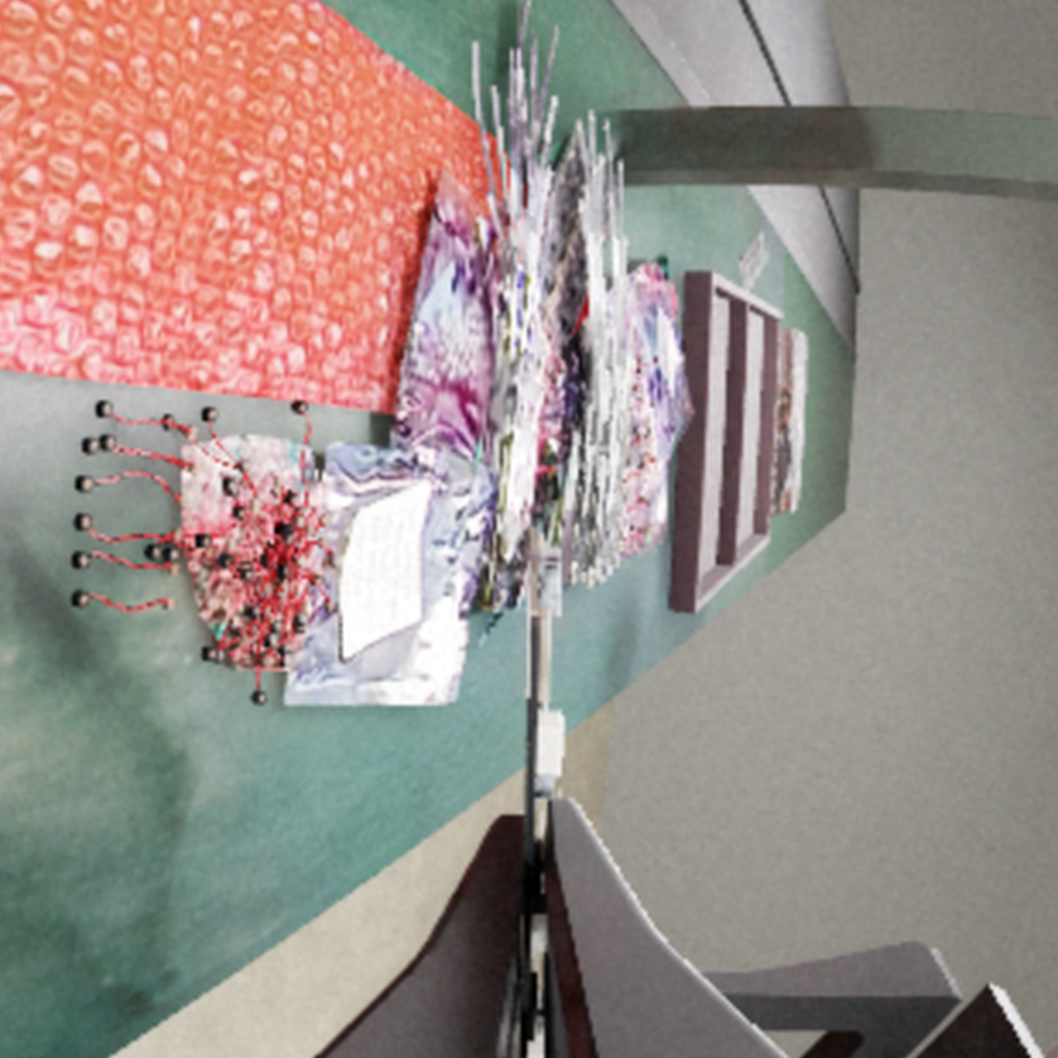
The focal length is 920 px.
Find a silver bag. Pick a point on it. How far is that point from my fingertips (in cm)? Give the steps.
Where the fingertips would meet: at (534, 843), depth ≈ 10.8 cm
Silver bag: at (398, 635), depth ≈ 36.6 cm
Ahead = object depth - fingertip depth = 36.6 - 10.8 = 25.8 cm
Right of the fingertips ≈ -4.2 cm
Down from the fingertips ≈ -1.1 cm
Total distance = sqrt(ahead^2 + right^2 + down^2) = sqrt(25.8^2 + (-4.2)^2 + (-1.1)^2) = 26.2 cm
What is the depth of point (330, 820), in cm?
35.1
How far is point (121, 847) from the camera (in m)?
0.250
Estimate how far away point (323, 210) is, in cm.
29.0
